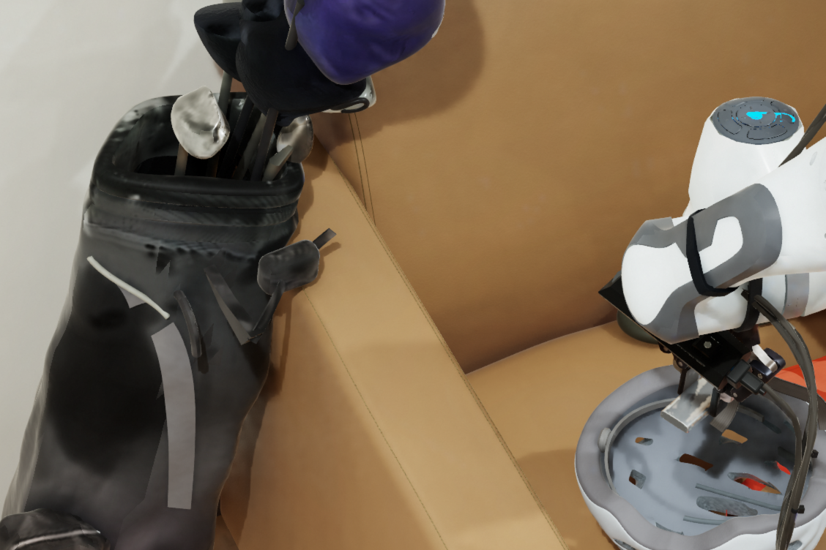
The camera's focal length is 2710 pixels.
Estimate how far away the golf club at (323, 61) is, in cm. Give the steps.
Real size ≈ 10.1 cm
Edge pixels: (281, 10), (354, 99)
Apparent size = sqrt((354 - 281)^2 + (99 - 10)^2) = 115 px
Distance from the camera = focal length * real size / apparent size = 2710 * 10.1 / 115 = 238.0 cm
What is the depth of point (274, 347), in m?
2.630
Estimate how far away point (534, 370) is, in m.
2.763
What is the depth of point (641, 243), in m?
2.134
